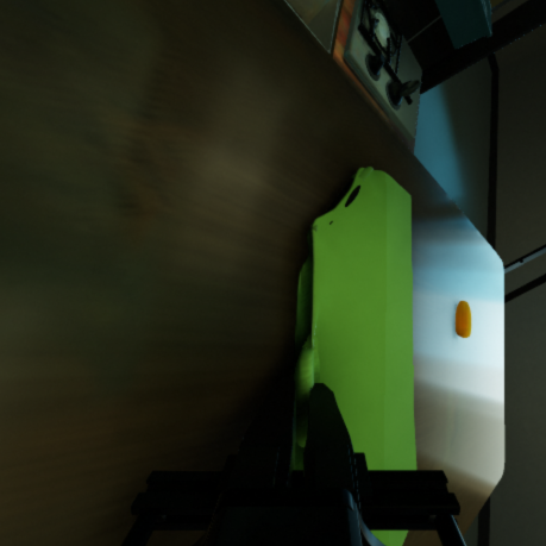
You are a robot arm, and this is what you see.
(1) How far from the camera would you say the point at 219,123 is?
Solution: 11.3 cm.
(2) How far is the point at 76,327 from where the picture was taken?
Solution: 9.3 cm.
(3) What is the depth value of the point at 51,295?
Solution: 9.0 cm.
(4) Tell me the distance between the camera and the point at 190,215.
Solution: 10.9 cm.
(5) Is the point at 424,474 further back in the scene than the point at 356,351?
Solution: No.
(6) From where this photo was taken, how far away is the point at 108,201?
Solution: 9.5 cm.
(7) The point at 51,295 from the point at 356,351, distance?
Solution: 14.1 cm.
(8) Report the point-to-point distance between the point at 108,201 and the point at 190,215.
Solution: 2.7 cm.
